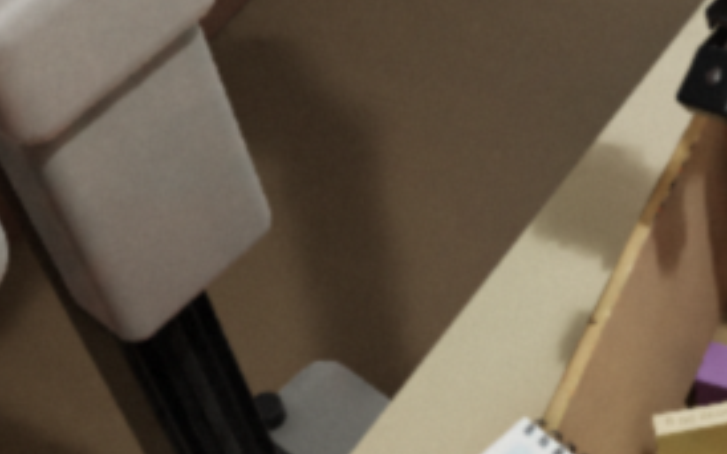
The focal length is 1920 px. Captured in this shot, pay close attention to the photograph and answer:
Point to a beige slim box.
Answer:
[680,442]

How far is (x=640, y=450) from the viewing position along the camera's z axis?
1427 mm

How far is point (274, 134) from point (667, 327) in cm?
149.8

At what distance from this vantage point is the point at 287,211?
2.758 m

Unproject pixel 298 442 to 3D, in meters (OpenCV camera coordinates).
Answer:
(-0.076, 0.253, 2.274)

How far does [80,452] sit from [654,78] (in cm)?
113.9

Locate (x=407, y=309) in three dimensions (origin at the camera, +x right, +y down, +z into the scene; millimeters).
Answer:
(60, 111, 2608)

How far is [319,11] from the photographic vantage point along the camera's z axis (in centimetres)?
299.5

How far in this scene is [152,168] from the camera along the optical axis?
1506 mm

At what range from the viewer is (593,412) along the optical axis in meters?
1.303

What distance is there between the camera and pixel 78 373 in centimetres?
265.3

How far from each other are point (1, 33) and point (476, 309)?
0.498 meters

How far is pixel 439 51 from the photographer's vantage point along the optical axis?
289.3 centimetres

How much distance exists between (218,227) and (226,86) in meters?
1.355

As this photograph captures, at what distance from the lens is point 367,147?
2.803m
